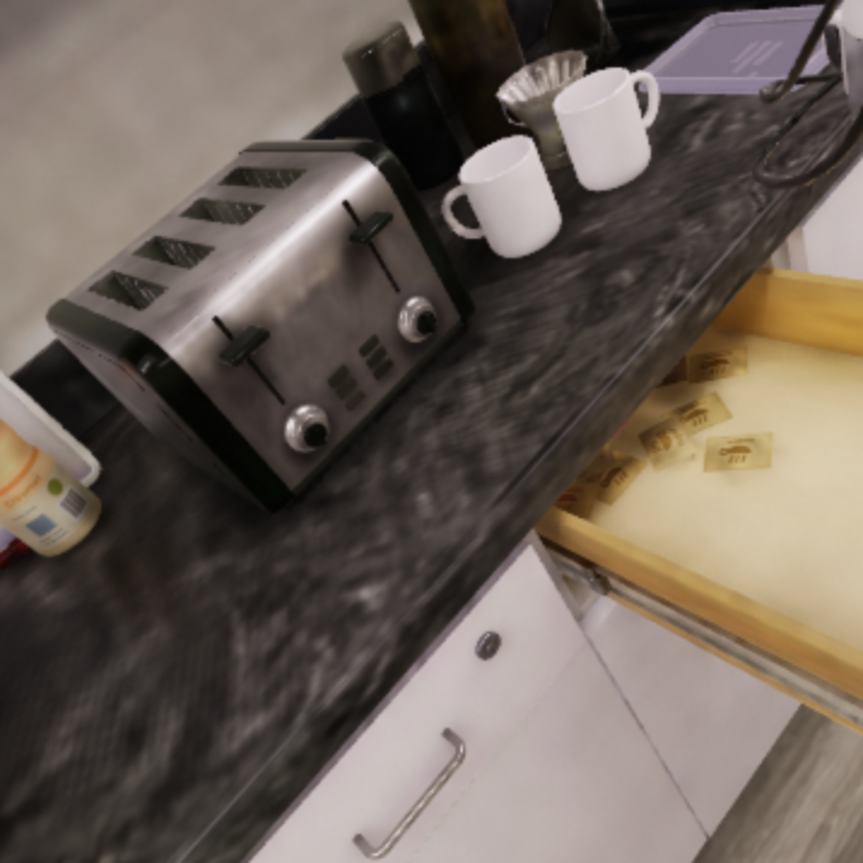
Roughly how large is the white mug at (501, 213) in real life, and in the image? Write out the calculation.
Actual span ≈ 11.2 cm
Endpoints: (478, 152), (518, 257)
Apparent span = sqrt((518 - 478)^2 + (257 - 152)^2) = 112 px
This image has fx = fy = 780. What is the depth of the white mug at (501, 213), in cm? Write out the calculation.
Distance = focal length * actual span / apparent span = 780 * 11.2 / 112 = 78.0 cm
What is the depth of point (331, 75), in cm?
101.3
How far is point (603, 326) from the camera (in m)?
0.660
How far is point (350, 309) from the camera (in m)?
0.649
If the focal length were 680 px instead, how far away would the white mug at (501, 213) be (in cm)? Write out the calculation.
Distance = focal length * actual span / apparent span = 680 * 11.2 / 112 = 68.0 cm
